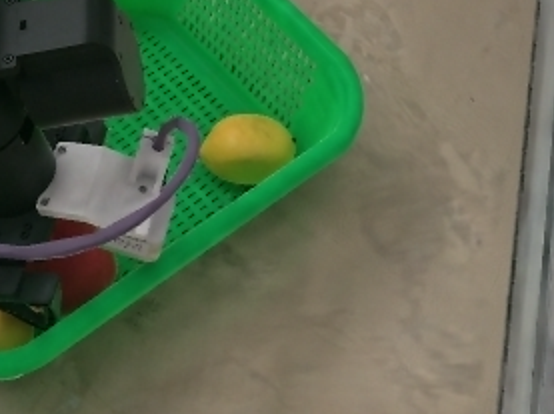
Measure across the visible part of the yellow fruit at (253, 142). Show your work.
True size ≈ 5.9 cm
Edges: (219, 177), (275, 121)
Size in pixels = √((275 − 219)² + (177 − 121)²) = 79 px
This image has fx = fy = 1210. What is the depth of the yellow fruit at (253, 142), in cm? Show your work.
Depth = focal length × true size ÷ size in pixels = 1210 × 5.9 ÷ 79 = 90.4 cm
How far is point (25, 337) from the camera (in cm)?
79.2
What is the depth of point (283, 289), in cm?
89.0
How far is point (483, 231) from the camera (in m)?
0.938
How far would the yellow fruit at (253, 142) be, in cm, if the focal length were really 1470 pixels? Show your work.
Depth = focal length × true size ÷ size in pixels = 1470 × 5.9 ÷ 79 = 109.8 cm
